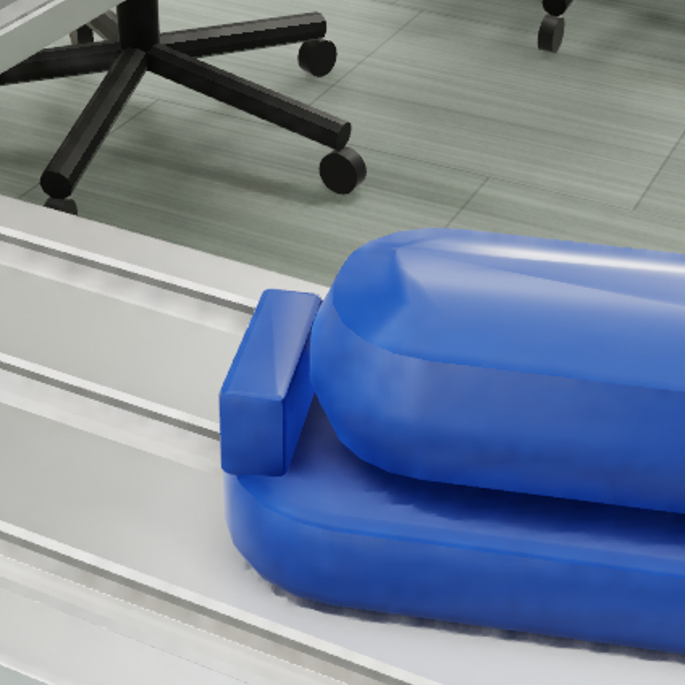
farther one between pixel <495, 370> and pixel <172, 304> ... pixel <172, 304>
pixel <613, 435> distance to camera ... 6.1 inches
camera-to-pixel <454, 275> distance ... 6.6 inches
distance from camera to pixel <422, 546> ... 6.5 inches
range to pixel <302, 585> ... 6.7 inches
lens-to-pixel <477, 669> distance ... 6.5 inches
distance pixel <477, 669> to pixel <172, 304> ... 3.8 inches
